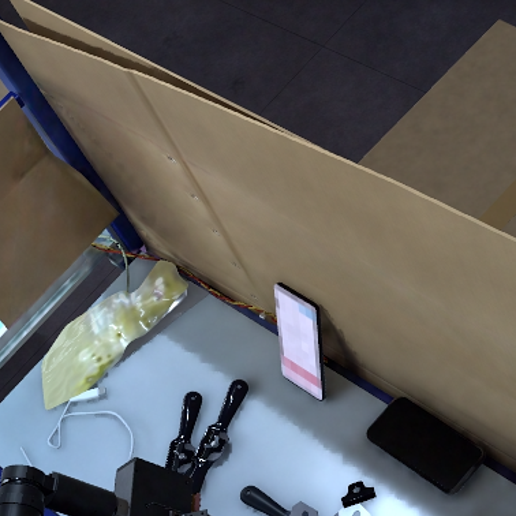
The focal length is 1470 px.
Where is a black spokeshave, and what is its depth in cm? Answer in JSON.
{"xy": [216, 434], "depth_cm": 198.9}
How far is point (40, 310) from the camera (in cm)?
224.0
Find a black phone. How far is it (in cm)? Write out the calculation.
Position in the image: (452, 462)
Opposite edges: (408, 469), (442, 421)
Size in pixels = √((442 - 408)² + (469 - 421)²) = 59 px
True size ≈ 7.7 cm
Distance from the camera = focal length × true size / size in pixels = 1470 × 7.7 / 59 = 191.8 cm
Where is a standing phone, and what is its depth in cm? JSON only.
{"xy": [296, 366], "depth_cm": 197.9}
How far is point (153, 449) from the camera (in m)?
2.02
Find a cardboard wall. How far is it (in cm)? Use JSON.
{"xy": [205, 190], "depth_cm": 183.8}
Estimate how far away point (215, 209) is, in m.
1.88
